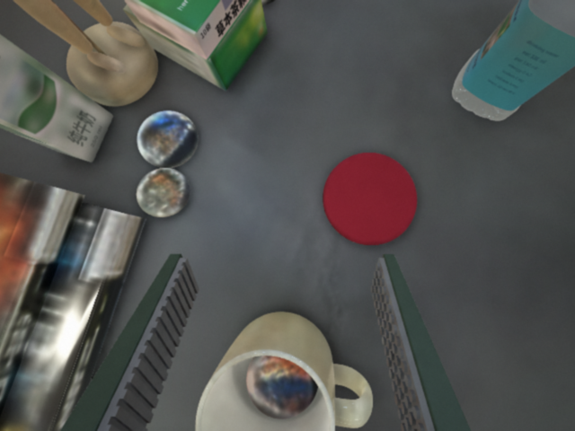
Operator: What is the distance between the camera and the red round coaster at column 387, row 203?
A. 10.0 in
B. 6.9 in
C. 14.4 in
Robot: A.
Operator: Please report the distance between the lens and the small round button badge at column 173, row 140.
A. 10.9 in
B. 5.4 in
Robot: A.
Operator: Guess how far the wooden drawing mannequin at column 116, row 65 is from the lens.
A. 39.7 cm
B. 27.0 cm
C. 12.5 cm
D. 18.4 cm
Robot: B.
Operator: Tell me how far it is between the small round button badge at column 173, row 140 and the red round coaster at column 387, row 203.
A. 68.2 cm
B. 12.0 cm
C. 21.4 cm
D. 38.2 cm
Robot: C.
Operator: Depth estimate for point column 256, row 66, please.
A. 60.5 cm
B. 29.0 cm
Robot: B.
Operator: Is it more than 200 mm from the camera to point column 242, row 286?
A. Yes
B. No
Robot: A.
